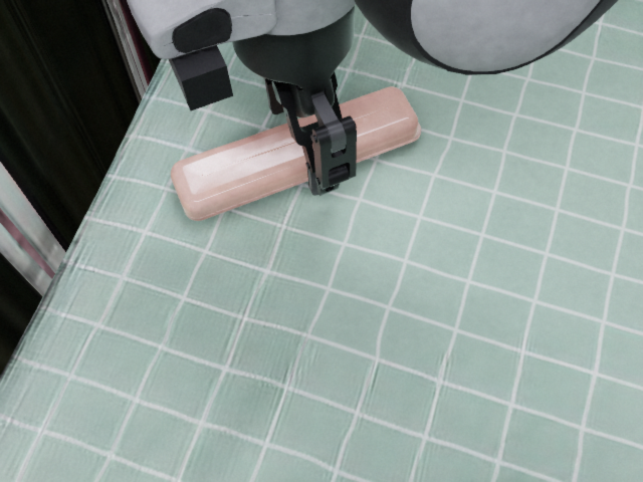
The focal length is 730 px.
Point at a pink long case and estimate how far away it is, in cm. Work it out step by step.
Position in the image: (210, 170)
Edge pixels: (229, 143), (249, 199)
Apparent span = sqrt((249 - 229)^2 + (199 - 143)^2) = 59 px
Actual span: about 4.5 cm
Distance = focal length * actual span / apparent span = 730 * 4.5 / 59 = 55.7 cm
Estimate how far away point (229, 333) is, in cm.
50.8
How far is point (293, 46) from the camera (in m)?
0.41
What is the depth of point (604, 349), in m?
0.50
